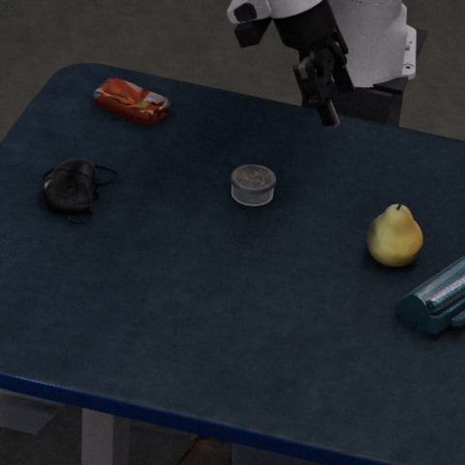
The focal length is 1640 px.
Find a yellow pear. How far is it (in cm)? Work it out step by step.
Location: (403, 241)
Edge pixels: (375, 218), (415, 258)
Size in pixels = √((415 - 375)² + (258 - 218)²) = 57 px
Actual size ≈ 7.5 cm
Depth = focal length · actual size / size in pixels = 1640 · 7.5 / 57 = 215.8 cm
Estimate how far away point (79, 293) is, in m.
2.096
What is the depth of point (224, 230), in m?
2.237
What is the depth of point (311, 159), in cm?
239.8
